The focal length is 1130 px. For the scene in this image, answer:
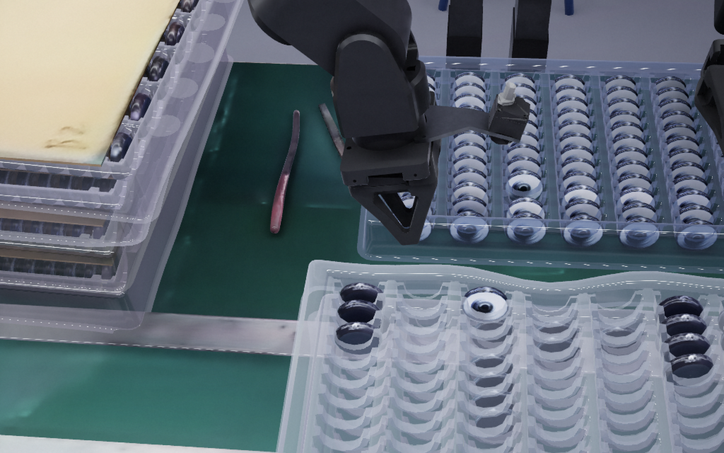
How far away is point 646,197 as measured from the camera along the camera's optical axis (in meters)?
1.104

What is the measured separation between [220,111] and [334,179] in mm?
172

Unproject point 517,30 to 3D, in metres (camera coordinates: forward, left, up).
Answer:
(1.602, -0.219, 0.276)

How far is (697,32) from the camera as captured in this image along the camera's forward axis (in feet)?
8.590

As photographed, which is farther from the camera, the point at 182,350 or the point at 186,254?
the point at 186,254

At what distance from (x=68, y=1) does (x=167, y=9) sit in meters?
0.097

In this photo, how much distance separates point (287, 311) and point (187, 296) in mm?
98

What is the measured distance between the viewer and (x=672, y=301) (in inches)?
36.93

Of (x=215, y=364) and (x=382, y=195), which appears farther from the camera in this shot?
(x=215, y=364)

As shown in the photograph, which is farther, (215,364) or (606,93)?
(606,93)

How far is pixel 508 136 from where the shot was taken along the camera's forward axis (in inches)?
32.95

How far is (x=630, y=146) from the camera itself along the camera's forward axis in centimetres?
114.5

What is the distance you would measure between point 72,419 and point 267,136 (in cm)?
39.7

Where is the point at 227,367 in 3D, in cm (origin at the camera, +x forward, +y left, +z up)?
(100.8, 12.0, -12.5)

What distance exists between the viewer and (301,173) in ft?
3.894

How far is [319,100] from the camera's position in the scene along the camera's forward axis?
127.3 cm

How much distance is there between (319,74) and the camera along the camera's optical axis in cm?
130.6
